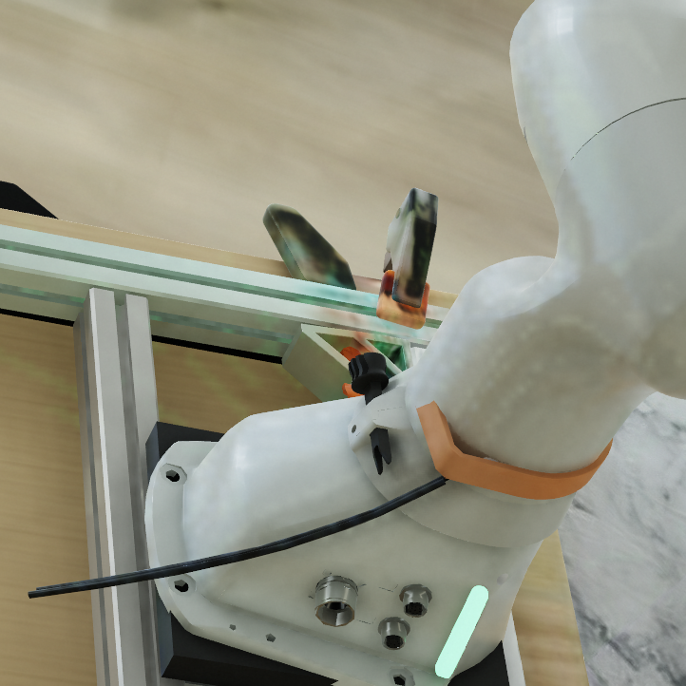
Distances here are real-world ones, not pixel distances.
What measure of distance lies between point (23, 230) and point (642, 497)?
18.73 inches

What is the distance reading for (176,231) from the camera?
3.075m

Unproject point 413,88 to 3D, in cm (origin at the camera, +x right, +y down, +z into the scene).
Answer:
(8.6, -31.0, 341.7)

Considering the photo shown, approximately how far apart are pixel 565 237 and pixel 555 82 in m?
0.081

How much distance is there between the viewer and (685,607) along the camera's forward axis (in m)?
1.856

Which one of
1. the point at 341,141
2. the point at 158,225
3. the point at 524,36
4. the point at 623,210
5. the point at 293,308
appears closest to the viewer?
the point at 623,210

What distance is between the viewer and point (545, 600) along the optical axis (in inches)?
68.51

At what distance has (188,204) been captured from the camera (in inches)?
122.56

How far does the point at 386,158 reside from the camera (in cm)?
330.3

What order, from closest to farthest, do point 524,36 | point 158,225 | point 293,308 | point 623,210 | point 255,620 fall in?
point 623,210 < point 524,36 < point 255,620 < point 293,308 < point 158,225

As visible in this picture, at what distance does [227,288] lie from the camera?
1781 mm

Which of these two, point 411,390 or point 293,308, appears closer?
point 411,390

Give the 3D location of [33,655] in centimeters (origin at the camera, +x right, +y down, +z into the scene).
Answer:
(-17.2, 17.4, 156.0)

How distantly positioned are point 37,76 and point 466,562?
175.0 centimetres

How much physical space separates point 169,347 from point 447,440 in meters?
0.346

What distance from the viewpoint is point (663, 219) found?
132.4 centimetres

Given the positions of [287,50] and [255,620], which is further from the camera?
[287,50]

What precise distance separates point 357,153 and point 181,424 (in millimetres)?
1590

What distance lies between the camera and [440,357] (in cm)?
148.2

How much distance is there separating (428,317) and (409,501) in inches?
14.27

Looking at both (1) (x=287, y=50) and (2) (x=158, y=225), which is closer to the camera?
(2) (x=158, y=225)

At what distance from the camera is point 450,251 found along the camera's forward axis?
3230mm

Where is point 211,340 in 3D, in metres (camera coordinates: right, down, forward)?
(-0.084, -0.002, 1.777)
